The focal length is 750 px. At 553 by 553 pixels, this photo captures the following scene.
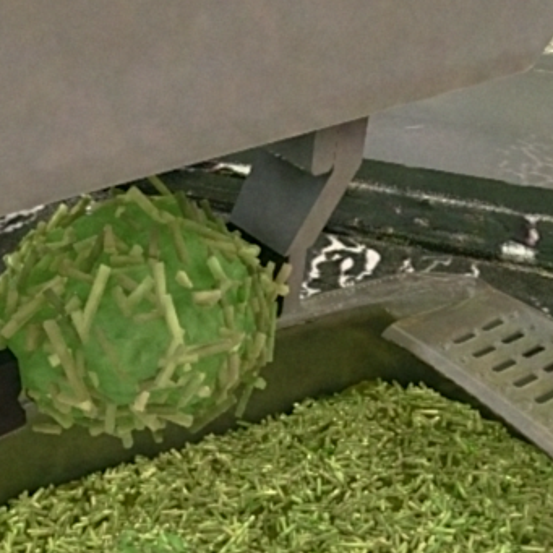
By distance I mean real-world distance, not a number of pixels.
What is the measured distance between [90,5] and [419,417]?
0.300m

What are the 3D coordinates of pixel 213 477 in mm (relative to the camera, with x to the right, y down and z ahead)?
(-27, 87, 321)

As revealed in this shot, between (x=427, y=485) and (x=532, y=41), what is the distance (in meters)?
0.214

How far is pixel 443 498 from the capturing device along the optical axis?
1.040 feet

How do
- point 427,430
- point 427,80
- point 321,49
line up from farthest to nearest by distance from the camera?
point 427,430, point 427,80, point 321,49

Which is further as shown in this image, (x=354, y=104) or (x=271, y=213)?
(x=271, y=213)

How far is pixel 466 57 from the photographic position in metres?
0.144

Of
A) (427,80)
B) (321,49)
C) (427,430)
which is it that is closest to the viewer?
(321,49)

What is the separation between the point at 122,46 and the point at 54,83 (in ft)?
0.034

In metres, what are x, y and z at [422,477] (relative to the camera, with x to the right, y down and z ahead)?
(0.062, 0.086, 0.327)

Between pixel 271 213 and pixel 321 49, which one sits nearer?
pixel 321 49

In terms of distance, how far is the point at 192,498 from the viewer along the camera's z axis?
311 mm

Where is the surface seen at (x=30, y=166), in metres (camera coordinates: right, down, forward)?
(-0.031, -0.014, 0.093)

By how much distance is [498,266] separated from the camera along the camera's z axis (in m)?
0.522

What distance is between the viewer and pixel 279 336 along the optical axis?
0.343m

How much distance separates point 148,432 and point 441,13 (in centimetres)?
23.7

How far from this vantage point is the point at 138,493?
1.024 ft

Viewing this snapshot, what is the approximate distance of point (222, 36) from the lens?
0.104m

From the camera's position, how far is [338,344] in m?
0.362

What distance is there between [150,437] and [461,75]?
0.746ft

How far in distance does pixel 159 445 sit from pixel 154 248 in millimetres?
223

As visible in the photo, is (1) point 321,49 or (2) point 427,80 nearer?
(1) point 321,49

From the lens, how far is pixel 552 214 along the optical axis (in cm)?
58.9
